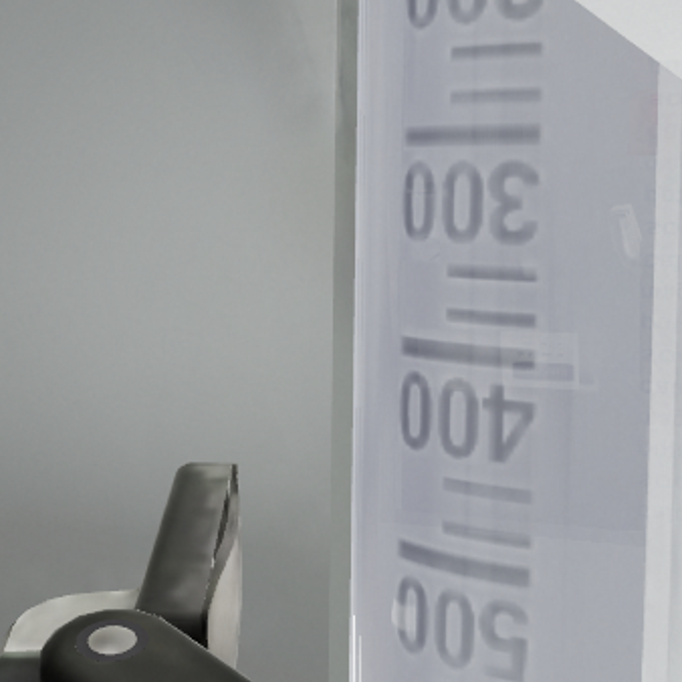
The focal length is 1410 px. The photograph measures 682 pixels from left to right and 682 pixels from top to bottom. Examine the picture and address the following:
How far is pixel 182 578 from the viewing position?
0.132m

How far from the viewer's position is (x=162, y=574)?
0.437 feet

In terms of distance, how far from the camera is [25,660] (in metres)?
0.124

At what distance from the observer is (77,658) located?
11.5 centimetres

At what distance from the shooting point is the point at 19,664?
12.4 centimetres

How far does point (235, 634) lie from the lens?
5.46 inches

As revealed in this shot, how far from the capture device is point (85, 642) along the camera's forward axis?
11.7cm
